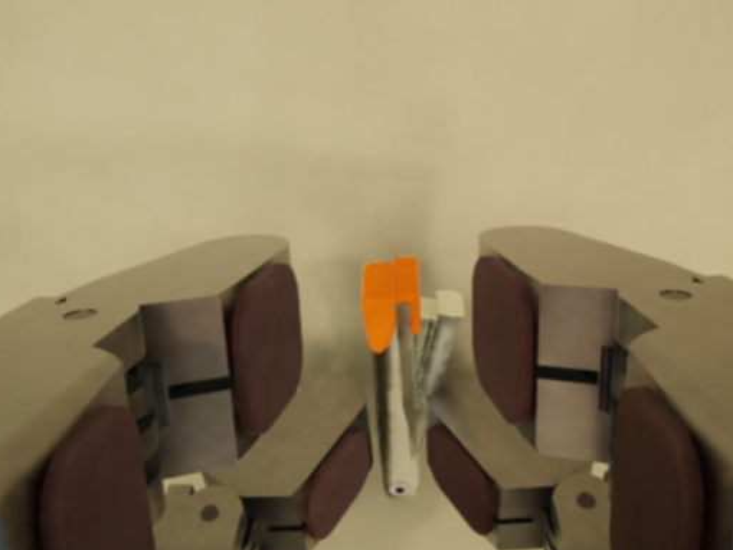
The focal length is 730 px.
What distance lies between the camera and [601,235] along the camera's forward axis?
0.783 ft

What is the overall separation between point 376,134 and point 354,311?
6.4 centimetres

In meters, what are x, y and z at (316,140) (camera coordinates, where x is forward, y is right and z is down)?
(0.228, -0.015, -0.042)

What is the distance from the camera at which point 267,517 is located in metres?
0.211

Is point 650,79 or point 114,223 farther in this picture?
point 114,223

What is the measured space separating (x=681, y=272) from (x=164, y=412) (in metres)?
0.094

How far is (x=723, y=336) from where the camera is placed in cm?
9.5

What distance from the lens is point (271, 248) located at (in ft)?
0.519

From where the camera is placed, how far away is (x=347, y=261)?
0.247 meters

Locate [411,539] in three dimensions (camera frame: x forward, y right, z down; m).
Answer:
(0.308, 0.019, 0.111)

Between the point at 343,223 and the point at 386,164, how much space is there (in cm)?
2.5

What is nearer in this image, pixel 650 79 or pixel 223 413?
pixel 223 413

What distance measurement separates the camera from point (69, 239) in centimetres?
24.8

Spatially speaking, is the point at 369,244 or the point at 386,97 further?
the point at 369,244

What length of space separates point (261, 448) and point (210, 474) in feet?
0.052

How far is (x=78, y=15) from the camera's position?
21.3 cm

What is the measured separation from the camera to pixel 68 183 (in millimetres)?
238
